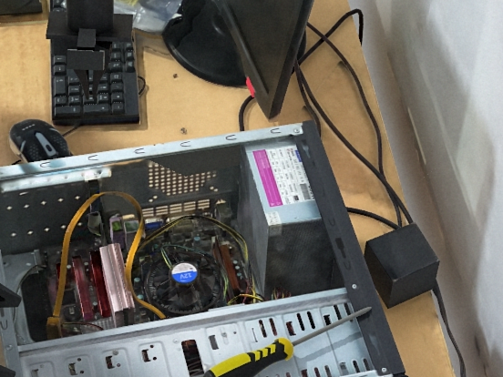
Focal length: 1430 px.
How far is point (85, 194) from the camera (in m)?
1.739
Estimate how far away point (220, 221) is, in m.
1.811
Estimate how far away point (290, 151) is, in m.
1.733
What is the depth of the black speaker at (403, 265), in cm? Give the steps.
Real size ≈ 8.8 cm
Endpoints: (388, 232), (417, 295)
Size in the image = √((417 - 388)² + (295 - 232)²) = 69 px
Distance from the camera = focal length × real size / size in the image = 1430 × 8.8 / 69 = 182.4 cm
